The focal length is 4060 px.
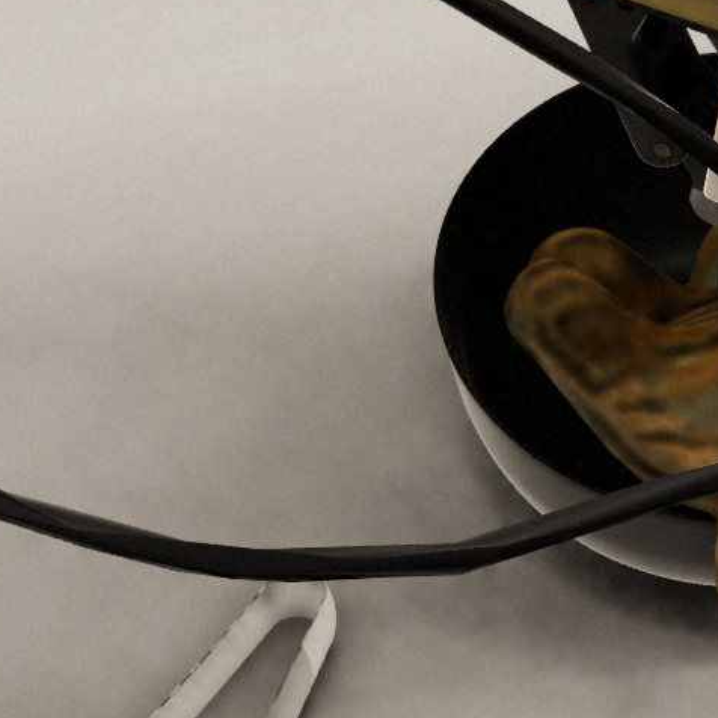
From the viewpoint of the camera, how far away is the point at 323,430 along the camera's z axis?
1.179 m

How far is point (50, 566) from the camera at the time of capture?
3.777ft

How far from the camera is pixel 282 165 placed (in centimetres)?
124.3

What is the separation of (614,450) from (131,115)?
9.94 inches

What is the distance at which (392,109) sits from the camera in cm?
125.6

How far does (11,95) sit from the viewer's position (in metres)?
1.263

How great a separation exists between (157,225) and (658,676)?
221 mm

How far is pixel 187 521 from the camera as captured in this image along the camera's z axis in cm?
116.0

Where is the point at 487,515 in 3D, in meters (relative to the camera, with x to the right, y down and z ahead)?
(0.037, 0.045, 1.158)

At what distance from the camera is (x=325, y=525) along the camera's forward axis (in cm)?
115.7

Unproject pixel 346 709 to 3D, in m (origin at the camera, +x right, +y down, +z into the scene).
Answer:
(-0.004, 0.097, 1.118)

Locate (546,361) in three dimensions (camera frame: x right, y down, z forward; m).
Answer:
(0.049, 0.001, 1.062)

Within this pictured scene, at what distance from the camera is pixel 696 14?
2.903ft

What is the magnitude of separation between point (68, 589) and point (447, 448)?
117 millimetres

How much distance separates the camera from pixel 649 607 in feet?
3.728

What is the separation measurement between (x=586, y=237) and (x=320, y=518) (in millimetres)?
121
